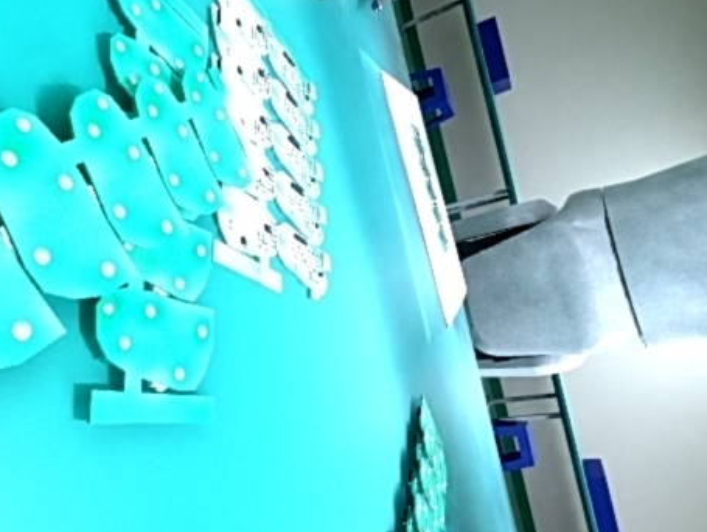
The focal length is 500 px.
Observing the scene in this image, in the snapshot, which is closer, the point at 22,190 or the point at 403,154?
the point at 22,190

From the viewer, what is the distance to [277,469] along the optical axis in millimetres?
138

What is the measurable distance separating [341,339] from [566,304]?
0.501m

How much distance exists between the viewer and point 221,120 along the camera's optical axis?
0.140 metres

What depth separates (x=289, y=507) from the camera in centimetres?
13.9

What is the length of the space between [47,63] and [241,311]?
0.075 metres

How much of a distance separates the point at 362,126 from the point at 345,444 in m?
0.194

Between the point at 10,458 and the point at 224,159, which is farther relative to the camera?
the point at 224,159

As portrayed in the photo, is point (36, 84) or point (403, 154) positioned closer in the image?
point (36, 84)

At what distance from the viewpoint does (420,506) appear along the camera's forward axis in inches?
8.51

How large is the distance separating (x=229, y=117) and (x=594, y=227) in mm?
584

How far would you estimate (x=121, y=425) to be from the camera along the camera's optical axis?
92 millimetres

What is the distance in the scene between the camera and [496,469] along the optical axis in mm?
469

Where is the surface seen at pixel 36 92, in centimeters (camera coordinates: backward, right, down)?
(-9.1, -6.1, -3.3)

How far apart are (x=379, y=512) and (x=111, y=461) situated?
0.138m

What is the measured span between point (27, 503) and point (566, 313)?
63.8 centimetres

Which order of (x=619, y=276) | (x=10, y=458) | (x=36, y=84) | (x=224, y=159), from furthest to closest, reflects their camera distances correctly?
(x=619, y=276) → (x=224, y=159) → (x=36, y=84) → (x=10, y=458)

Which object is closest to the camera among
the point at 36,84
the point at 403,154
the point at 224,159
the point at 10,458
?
the point at 10,458

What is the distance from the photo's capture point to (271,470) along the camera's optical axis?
135 millimetres

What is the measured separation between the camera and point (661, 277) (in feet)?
1.958

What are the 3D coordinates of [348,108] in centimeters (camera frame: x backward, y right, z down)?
(-28.7, -0.4, -9.0)

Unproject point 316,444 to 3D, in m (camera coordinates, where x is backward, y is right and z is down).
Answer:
(-0.162, -0.013, 0.059)

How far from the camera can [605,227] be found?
0.630 meters
